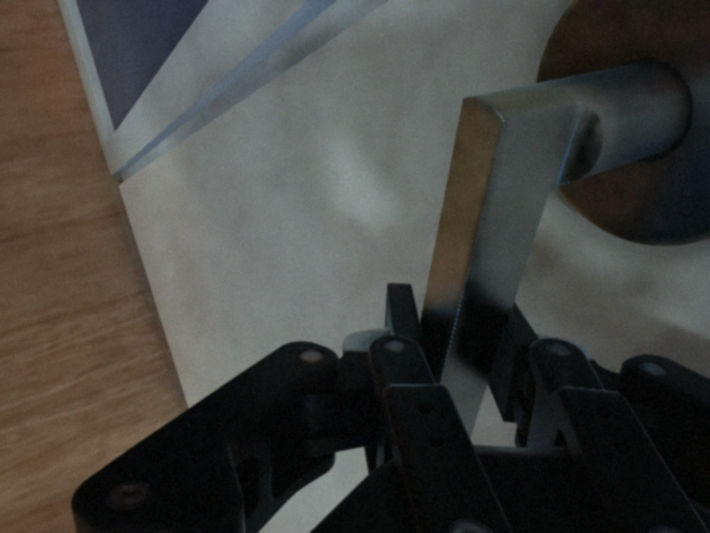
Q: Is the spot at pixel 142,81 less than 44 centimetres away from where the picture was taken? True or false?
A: False
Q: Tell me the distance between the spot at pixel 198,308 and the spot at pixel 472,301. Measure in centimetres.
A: 59.2
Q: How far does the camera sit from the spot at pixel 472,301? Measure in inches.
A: 5.1
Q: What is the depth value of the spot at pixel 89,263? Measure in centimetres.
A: 93.1
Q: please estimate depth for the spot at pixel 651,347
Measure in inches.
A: 6.5
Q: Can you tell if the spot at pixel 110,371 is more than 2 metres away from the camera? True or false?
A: False
